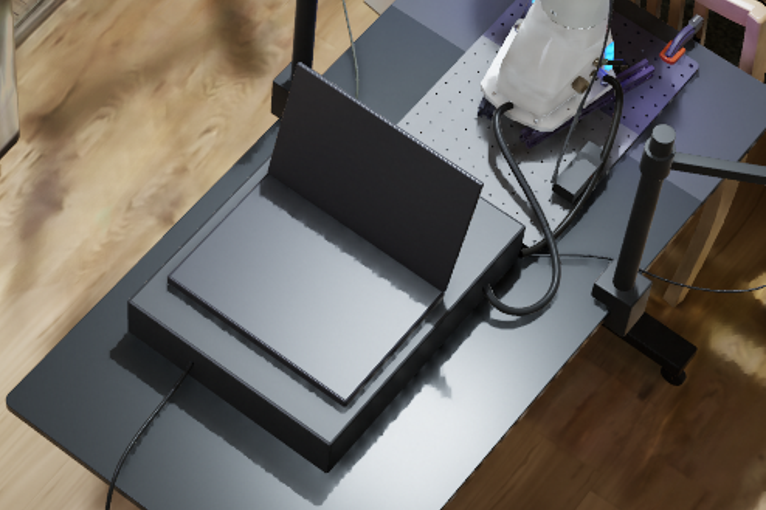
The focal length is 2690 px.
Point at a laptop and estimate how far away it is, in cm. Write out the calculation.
Pixel: (360, 230)
Edges: (260, 347), (403, 130)
Size in the image = √((403 − 260)² + (347 − 130)²) = 260 px
Actual size ≈ 37.4 cm
Distance = focal length × actual size ÷ size in the image = 2690 × 37.4 ÷ 260 = 386.9 cm
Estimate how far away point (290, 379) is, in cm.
384.4
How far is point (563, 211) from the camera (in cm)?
411.3
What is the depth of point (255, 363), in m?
3.856
